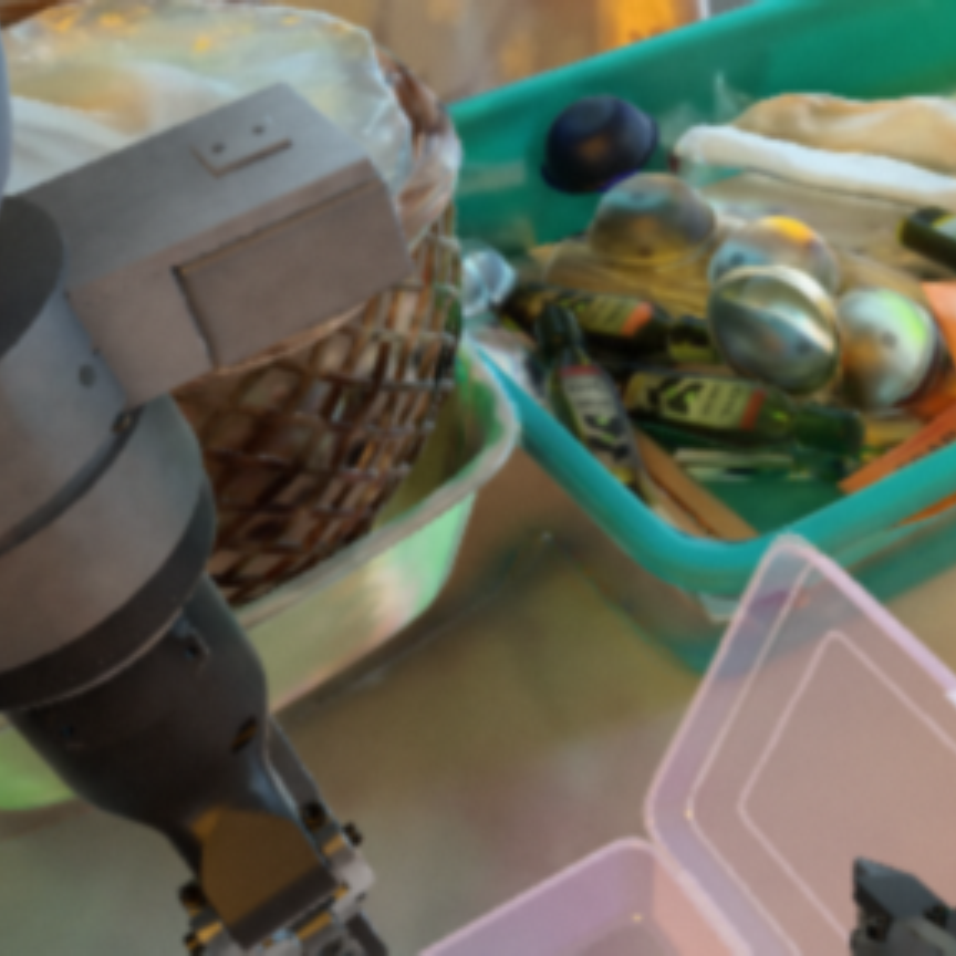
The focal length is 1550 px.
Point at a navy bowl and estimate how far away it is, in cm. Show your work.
Position in the image: (572, 160)
Edge pixels: (544, 146), (656, 146)
Apparent span = 656 - 544 = 112 px
True span ≈ 5.1 cm
Depth = focal length × true span / apparent span = 1550 × 5.1 / 112 = 70.6 cm
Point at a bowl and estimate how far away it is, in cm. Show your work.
Position in the image: (625, 217)
Edge pixels: (590, 220), (716, 220)
Apparent span = 716 - 590 = 126 px
True span ≈ 5.7 cm
Depth = focal length × true span / apparent span = 1550 × 5.7 / 126 = 70.1 cm
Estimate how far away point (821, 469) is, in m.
0.626
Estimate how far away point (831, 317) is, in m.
0.574
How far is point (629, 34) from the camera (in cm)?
130.4
